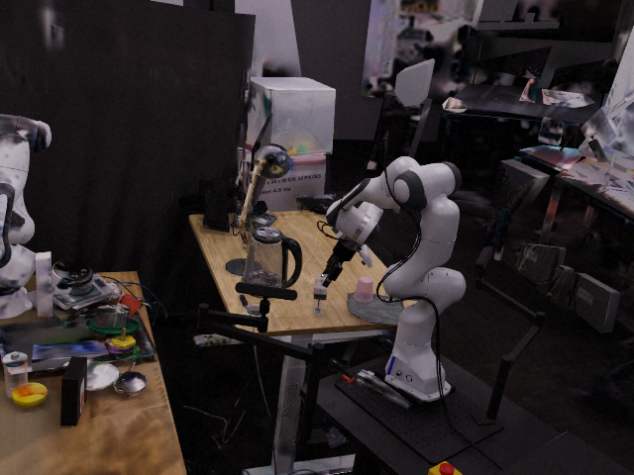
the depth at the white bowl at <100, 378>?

217 cm

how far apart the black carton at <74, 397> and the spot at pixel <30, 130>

87 cm

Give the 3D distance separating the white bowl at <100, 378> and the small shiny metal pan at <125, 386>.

8 cm

